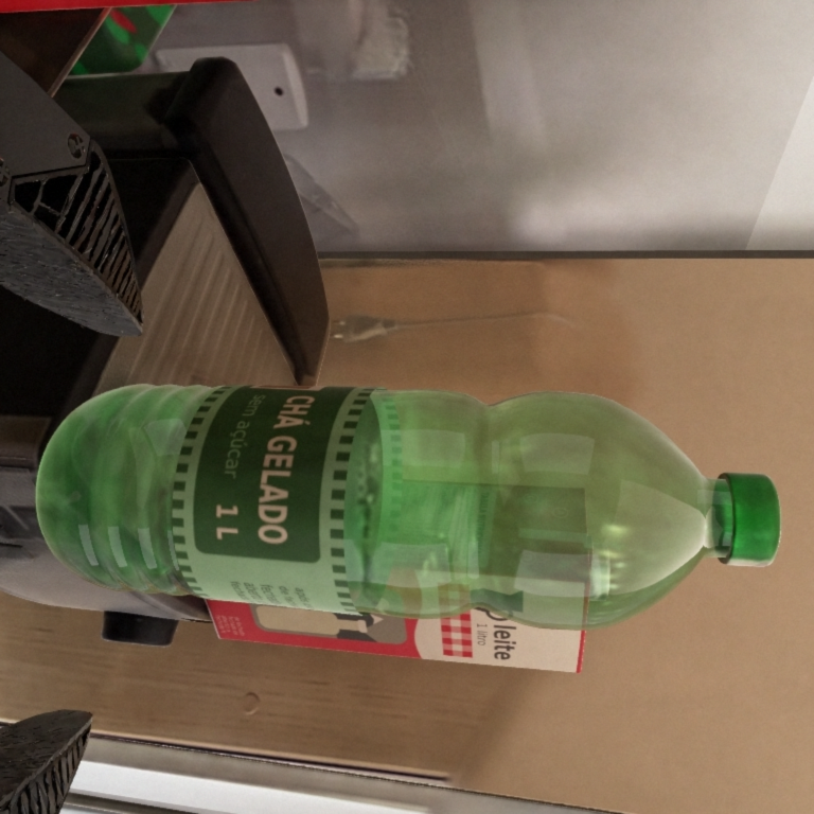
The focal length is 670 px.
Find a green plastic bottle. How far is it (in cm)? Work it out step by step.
Pixel: (194, 506)
Edge pixels: (36, 482), (732, 519)
Span in pixels = √((732 − 36)² + (519 − 482)²) = 697 px
True span ≈ 22.7 cm
Depth = focal length × true span / span in pixels = 670 × 22.7 / 697 = 21.8 cm
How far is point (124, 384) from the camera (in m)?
0.286
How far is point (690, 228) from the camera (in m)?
0.630
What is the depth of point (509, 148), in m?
0.583
